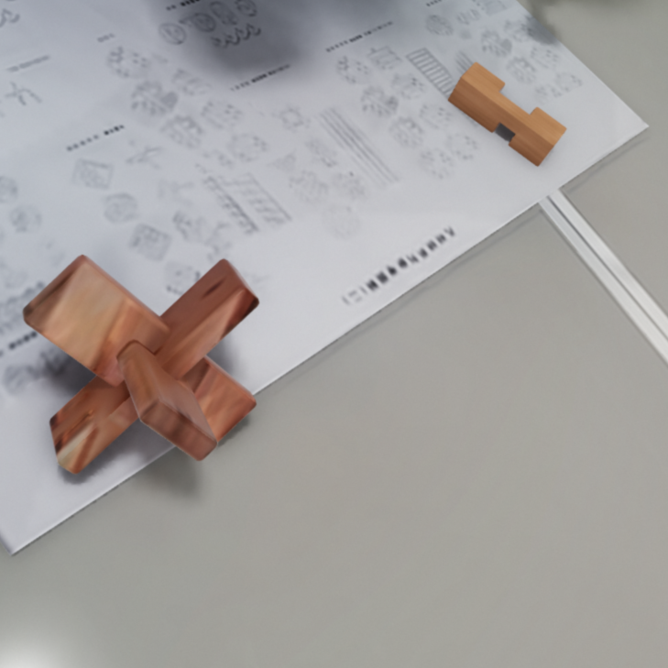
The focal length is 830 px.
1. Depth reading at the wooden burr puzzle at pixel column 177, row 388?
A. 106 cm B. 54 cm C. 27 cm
C.
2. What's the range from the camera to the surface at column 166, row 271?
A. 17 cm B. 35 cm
B.
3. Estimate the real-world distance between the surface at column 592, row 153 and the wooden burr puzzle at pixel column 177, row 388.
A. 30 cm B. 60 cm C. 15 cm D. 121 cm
A.
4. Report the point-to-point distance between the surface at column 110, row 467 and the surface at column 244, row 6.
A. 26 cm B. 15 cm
A.
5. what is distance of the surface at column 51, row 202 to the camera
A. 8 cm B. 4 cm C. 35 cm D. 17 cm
C.
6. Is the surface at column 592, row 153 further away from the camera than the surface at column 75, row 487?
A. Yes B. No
A.
